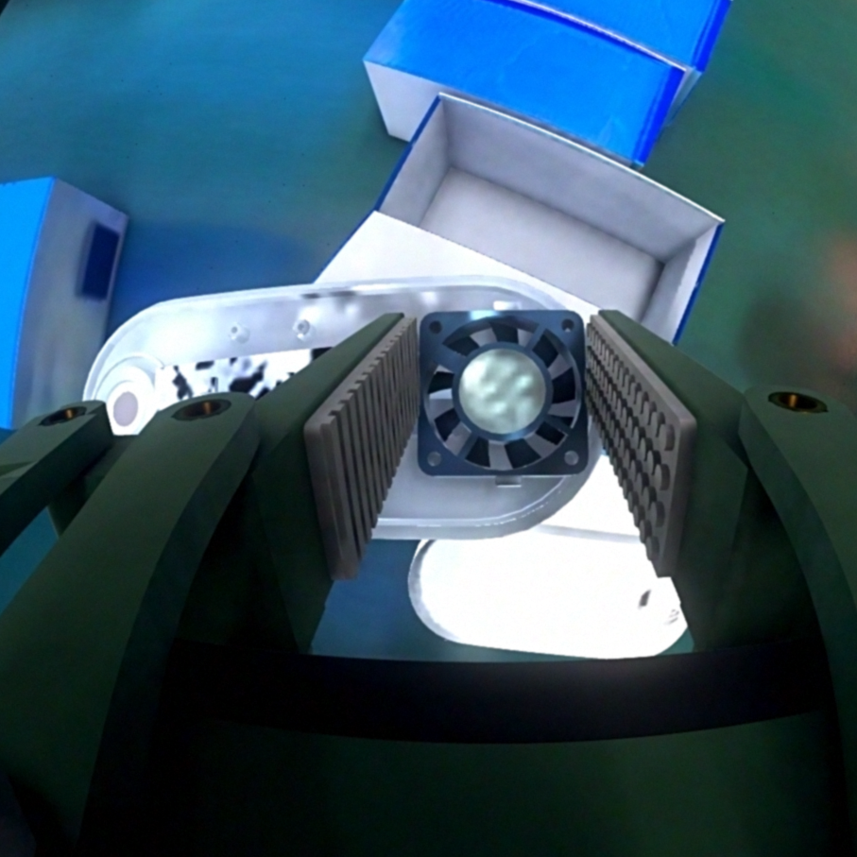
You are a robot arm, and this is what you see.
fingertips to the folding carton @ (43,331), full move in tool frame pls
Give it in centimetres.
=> 32.0 left, then 1.1 down, then 17.2 forward
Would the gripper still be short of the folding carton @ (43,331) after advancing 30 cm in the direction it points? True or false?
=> false
